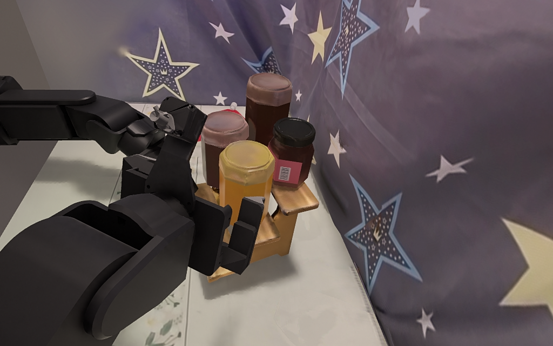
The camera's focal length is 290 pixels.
the spot at pixel (528,18) distance to camera = 8.5 in
the spot at pixel (384,284) distance from lens = 17.3 in
the spot at pixel (426,161) z-depth = 13.1 in
measured depth of the spot at pixel (399,225) = 16.2 in
d(the spot at pixel (384,284), the spot at pixel (426,161)) = 8.2 in
the spot at pixel (416,44) depth (from camera) = 11.8 in
the spot at pixel (375,149) observed depth = 17.0 in
